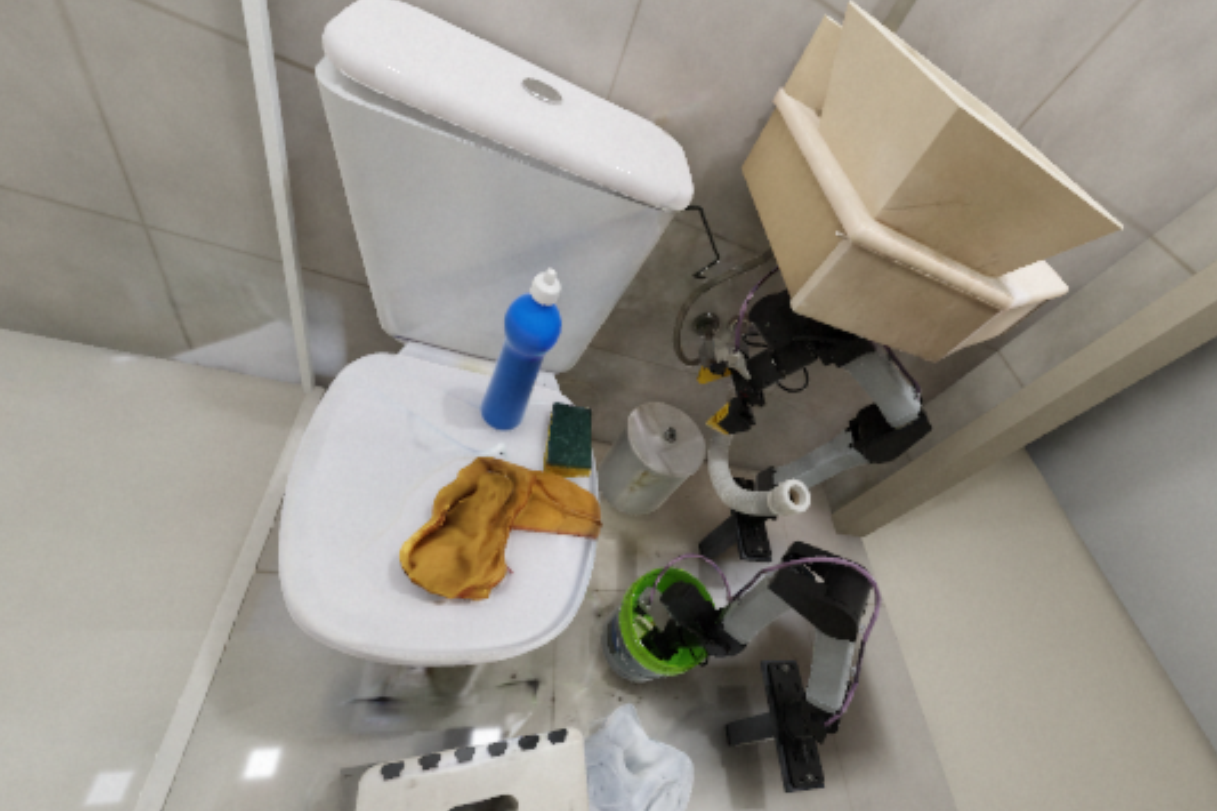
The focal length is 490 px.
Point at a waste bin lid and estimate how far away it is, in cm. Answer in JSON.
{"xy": [651, 432], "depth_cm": 112.6}
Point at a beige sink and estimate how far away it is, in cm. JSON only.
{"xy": [962, 218], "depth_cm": 51.4}
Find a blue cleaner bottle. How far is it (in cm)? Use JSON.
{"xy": [542, 325], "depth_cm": 54.4}
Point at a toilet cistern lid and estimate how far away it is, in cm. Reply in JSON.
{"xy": [629, 163], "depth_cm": 56.5}
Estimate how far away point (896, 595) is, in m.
1.517
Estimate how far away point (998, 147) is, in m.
0.436
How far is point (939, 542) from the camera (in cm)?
177.2
